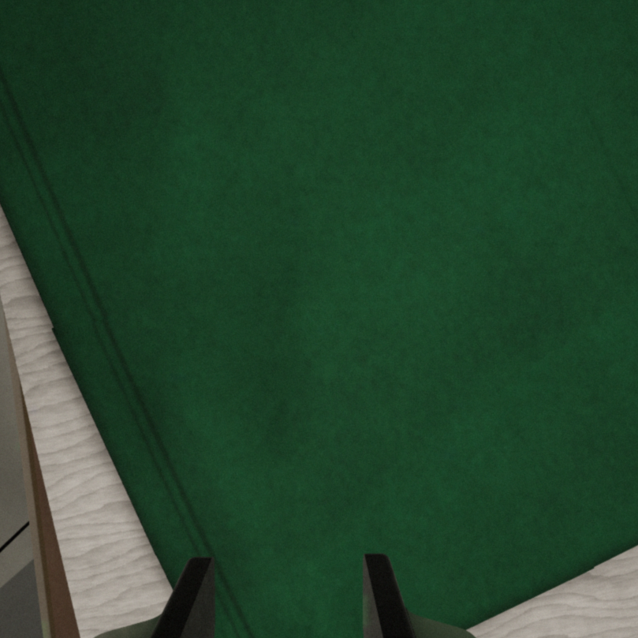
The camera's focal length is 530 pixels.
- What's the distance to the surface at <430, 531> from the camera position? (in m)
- 0.188 meters
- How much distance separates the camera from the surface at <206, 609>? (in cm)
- 12.0 centimeters
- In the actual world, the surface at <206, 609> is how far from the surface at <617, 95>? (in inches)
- 8.2 inches
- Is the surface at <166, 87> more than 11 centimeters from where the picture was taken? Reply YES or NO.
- YES
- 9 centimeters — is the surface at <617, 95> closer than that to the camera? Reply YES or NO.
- NO
